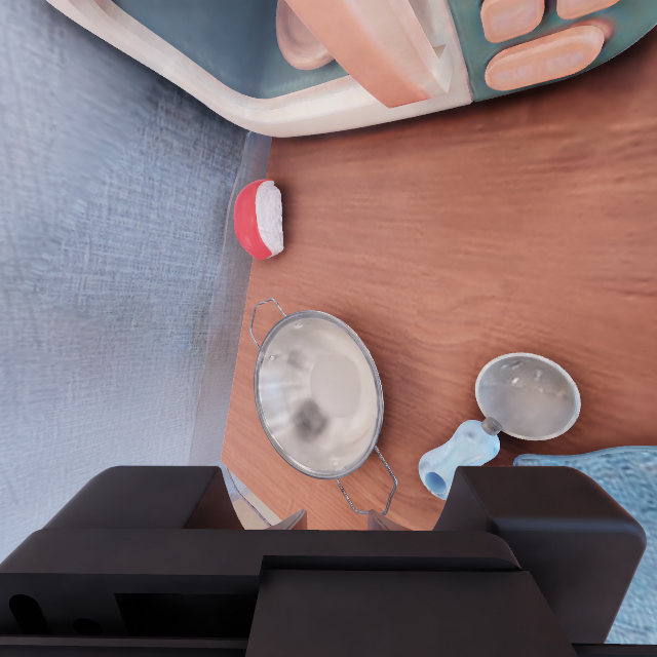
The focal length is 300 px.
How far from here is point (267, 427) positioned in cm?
20.1

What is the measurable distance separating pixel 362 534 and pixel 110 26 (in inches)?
9.31

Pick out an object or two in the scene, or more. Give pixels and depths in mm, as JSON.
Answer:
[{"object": "silver metal wok", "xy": [296, 406], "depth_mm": 214}]

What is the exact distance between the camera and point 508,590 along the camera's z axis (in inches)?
1.20

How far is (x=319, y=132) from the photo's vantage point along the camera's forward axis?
201mm

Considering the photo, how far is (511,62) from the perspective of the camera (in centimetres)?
11.4

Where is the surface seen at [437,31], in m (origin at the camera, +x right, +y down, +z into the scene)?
(0.040, -0.110, 0.110)

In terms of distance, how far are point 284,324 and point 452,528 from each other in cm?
15.4

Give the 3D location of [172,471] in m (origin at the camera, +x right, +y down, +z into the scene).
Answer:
(-0.024, 0.022, 0.046)

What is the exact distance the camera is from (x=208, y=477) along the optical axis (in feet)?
0.15

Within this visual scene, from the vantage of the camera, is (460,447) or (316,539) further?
(460,447)

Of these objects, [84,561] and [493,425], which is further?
[493,425]

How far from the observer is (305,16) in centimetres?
9.5

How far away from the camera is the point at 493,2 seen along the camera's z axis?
0.09 metres

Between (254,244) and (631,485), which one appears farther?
(254,244)

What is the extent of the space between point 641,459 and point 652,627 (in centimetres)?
5.9

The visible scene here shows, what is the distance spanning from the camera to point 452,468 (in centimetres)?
13.5
